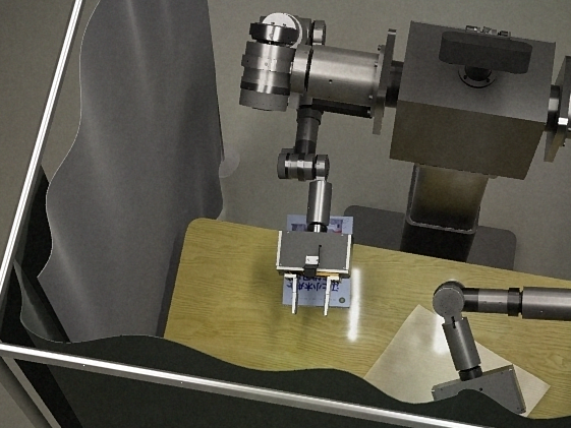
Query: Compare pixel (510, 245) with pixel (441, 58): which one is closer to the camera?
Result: It's pixel (441, 58).
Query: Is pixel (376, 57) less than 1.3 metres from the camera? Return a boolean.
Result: False
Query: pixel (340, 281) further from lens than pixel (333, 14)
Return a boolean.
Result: False
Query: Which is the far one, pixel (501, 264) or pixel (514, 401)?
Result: Probably pixel (501, 264).
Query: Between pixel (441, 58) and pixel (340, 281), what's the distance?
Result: My estimate is 0.62 metres.
